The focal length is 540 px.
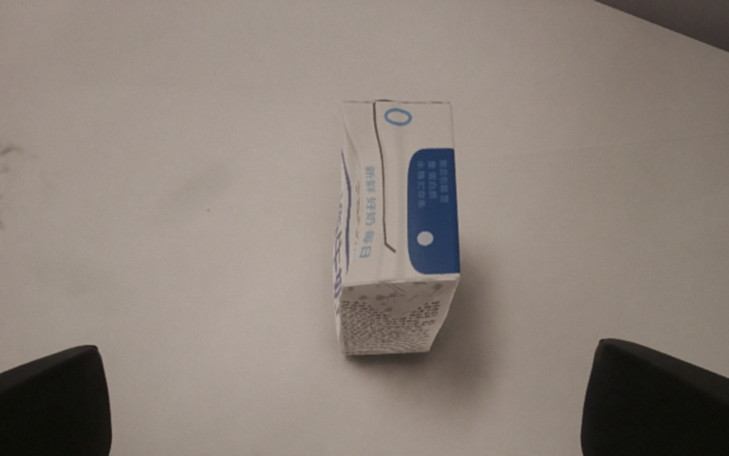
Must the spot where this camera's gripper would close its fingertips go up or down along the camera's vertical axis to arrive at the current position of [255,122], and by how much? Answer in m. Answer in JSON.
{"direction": "up", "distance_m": 0.088}

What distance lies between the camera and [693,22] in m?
0.324

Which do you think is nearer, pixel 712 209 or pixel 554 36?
pixel 712 209

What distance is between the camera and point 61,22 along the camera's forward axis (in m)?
0.338

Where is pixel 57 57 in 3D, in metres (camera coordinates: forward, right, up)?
(0.326, -0.184, 0.102)

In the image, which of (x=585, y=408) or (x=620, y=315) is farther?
(x=620, y=315)

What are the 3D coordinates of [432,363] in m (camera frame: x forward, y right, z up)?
(0.251, 0.031, -0.062)

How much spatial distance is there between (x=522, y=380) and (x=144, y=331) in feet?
0.583

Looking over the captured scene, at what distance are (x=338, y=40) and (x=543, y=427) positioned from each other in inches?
9.46

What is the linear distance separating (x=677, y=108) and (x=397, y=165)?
22.1 cm

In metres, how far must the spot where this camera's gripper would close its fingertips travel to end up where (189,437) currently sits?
0.171

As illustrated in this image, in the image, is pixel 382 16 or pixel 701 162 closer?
pixel 701 162

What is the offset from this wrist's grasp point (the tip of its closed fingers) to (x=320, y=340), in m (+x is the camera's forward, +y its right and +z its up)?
(0.158, -0.017, -0.024)

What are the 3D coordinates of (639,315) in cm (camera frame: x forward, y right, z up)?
(25.9, 13.1, -4.2)

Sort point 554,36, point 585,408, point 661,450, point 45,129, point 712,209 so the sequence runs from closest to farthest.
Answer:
point 661,450
point 585,408
point 712,209
point 45,129
point 554,36

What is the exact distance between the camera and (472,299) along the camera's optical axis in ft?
0.862

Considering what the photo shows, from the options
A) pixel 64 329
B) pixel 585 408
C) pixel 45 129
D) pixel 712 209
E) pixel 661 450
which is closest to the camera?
pixel 661 450

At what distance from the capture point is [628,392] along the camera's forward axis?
0.081 metres

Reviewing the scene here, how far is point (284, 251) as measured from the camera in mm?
274

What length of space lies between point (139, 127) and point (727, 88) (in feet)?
1.104

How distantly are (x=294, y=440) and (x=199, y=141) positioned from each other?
166 millimetres

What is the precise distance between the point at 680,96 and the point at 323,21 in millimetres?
214

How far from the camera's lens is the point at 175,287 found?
267 mm

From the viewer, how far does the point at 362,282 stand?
15.9 centimetres

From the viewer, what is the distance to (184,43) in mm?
330

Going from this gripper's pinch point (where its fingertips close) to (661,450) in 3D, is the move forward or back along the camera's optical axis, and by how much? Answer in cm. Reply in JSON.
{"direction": "back", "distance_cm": 2.4}

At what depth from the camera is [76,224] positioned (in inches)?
11.06
